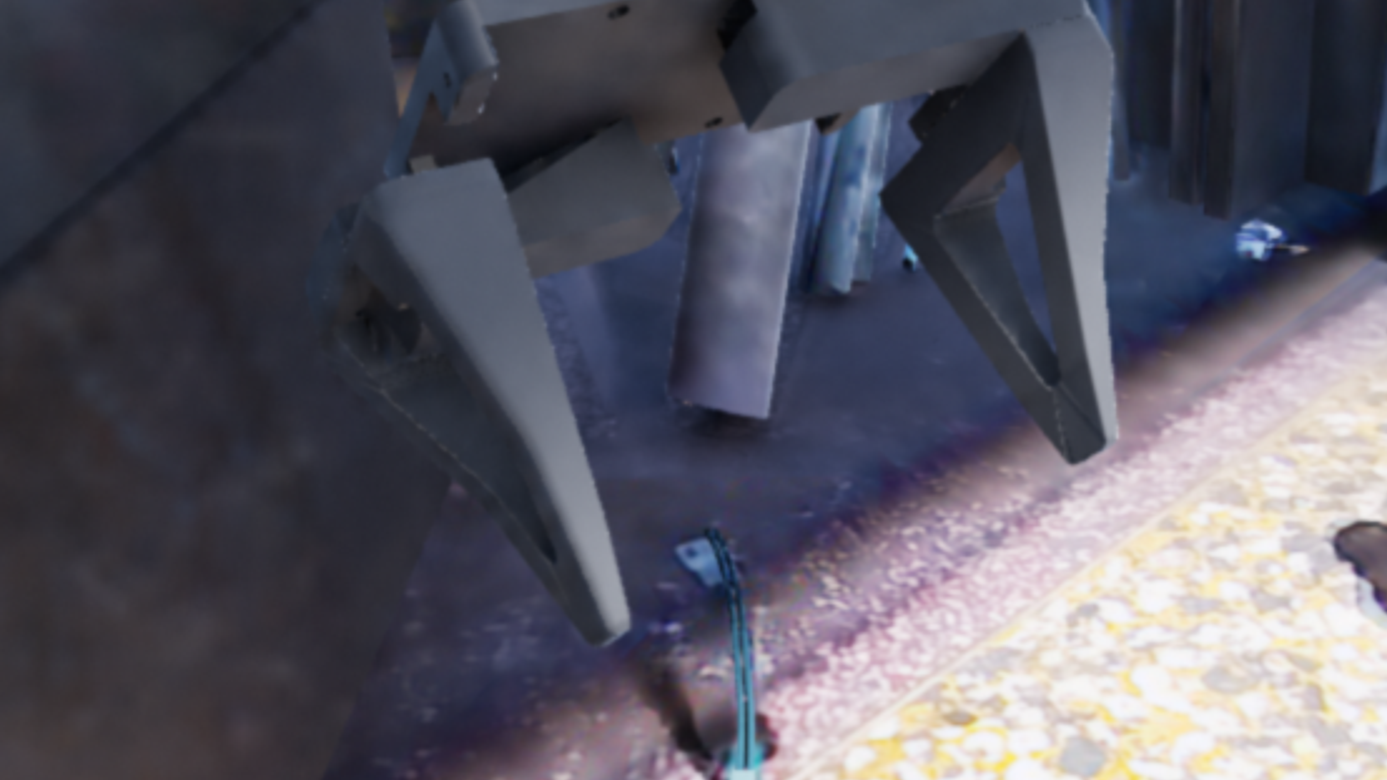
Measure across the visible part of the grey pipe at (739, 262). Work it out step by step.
Real size ≈ 4.7 cm
Edge pixels: (685, 255), (789, 270)
Size in the image = √((789 - 685)² + (270 - 255)²) = 105 px
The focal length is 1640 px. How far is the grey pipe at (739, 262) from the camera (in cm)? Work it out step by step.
Distance = focal length × real size / size in the image = 1640 × 4.7 / 105 = 73.4 cm
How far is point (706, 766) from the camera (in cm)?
54.8
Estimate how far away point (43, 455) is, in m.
0.33
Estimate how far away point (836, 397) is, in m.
0.77
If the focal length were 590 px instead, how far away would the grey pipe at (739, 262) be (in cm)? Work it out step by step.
Distance = focal length × real size / size in the image = 590 × 4.7 / 105 = 26.4 cm
